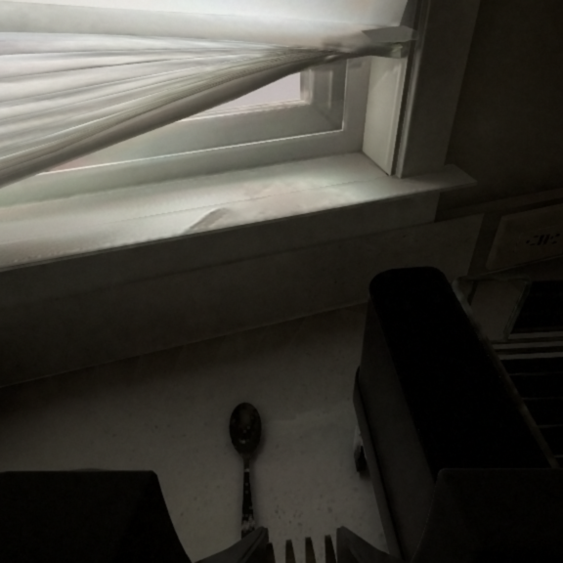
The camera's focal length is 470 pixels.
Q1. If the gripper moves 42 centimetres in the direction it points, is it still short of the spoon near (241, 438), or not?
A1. No

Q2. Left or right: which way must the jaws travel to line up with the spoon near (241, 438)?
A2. The spoon near (241, 438)? left.

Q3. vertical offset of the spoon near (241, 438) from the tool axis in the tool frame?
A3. It's 18.7 centimetres down in the gripper's frame.

